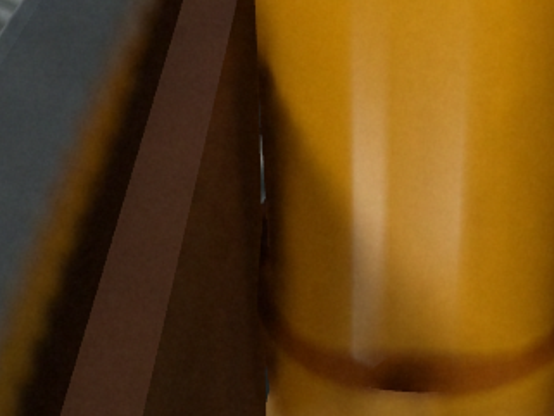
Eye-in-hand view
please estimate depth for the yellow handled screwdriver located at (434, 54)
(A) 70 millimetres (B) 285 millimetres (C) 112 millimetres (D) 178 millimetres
A
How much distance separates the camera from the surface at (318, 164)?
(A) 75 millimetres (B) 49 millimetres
A
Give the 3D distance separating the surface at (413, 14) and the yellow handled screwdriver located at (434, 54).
2 millimetres
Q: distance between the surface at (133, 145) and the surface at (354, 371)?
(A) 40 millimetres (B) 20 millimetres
B
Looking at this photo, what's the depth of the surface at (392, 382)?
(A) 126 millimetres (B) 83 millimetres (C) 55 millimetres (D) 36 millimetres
B
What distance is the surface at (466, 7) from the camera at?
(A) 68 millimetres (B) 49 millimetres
A
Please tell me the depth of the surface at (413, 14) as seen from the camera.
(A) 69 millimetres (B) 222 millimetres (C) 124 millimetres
A
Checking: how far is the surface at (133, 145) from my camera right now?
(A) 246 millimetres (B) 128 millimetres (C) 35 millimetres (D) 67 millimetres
D
